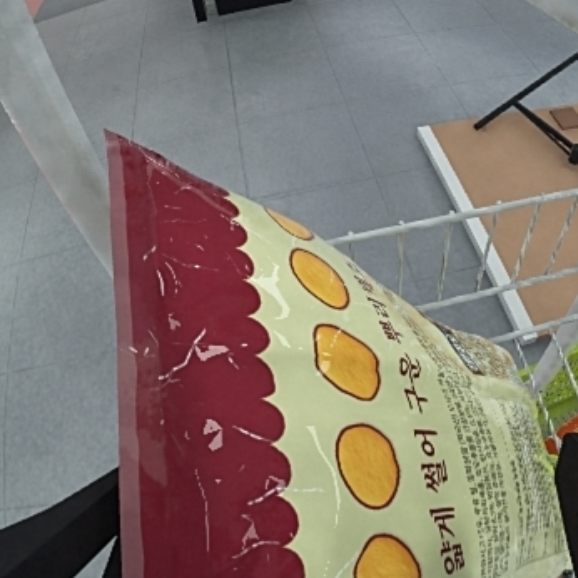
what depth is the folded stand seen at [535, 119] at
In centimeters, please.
152.1 cm, roughly.
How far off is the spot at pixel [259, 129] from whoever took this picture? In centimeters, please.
Close to 177.4 cm.
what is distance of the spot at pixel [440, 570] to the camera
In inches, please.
It's roughly 4.4 in from the lens.
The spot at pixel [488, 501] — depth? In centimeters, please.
Somewhere near 13.3 cm.
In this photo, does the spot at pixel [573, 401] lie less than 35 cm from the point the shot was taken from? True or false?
false
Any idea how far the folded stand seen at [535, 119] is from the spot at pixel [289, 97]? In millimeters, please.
~866 mm
